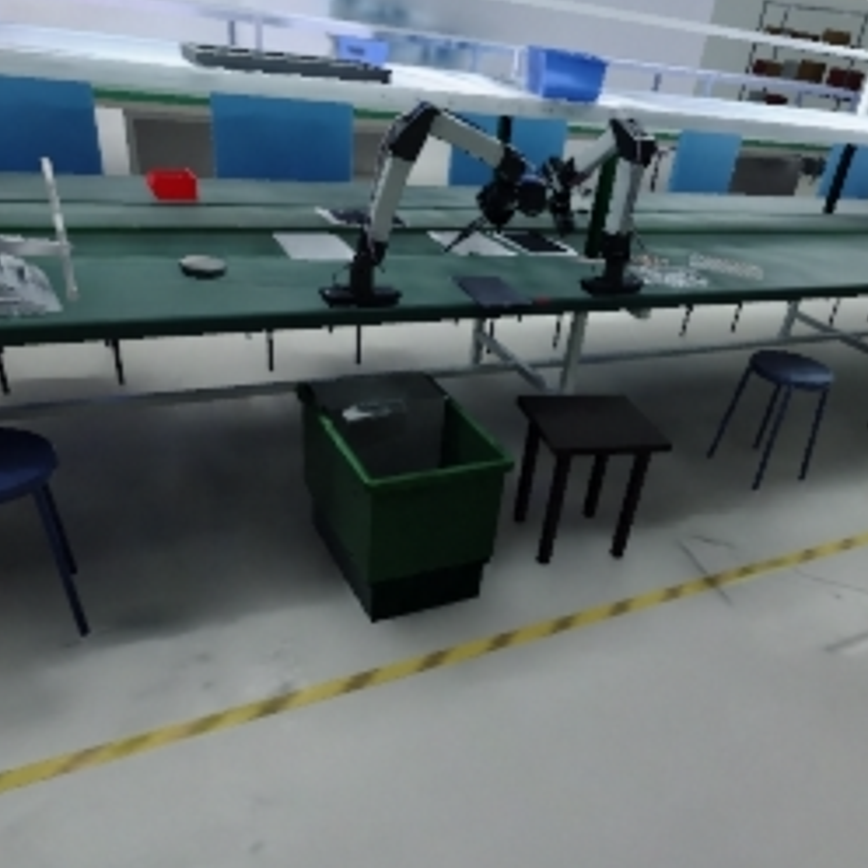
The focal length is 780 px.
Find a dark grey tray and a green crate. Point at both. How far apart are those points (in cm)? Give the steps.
Dark grey tray: at (215, 61), depth ≈ 185.2 cm
Green crate: at (449, 530), depth ≈ 200.6 cm
Offset across the image ≈ 123.7 cm
Depth offset = 200.6 − 185.2 = 15.4 cm
Straight-line distance = √(offset across the image² + depth offset²) = √(123.7² + 15.4²) = 124.7 cm
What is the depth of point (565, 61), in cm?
228.4
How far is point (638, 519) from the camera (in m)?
2.684
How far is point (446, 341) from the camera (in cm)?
379.5
